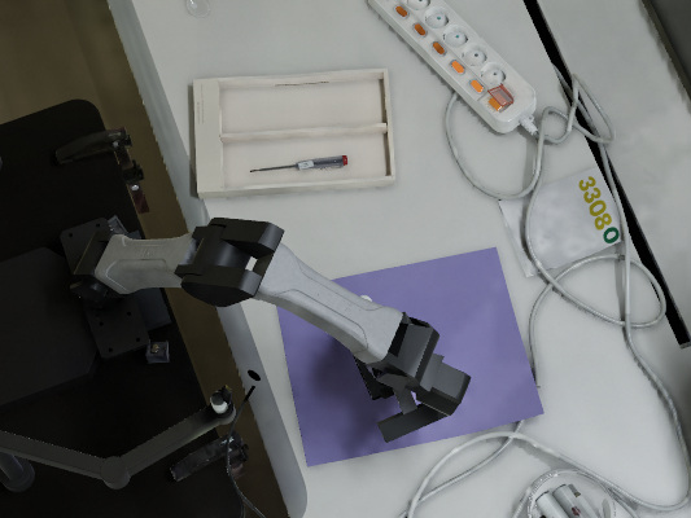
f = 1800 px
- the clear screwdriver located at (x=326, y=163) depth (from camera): 258 cm
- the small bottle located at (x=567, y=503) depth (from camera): 236 cm
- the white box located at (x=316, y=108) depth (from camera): 263 cm
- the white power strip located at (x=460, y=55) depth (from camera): 260 cm
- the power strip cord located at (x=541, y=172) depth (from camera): 255 cm
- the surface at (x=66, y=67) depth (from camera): 348 cm
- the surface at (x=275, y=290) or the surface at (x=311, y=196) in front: the surface at (x=275, y=290)
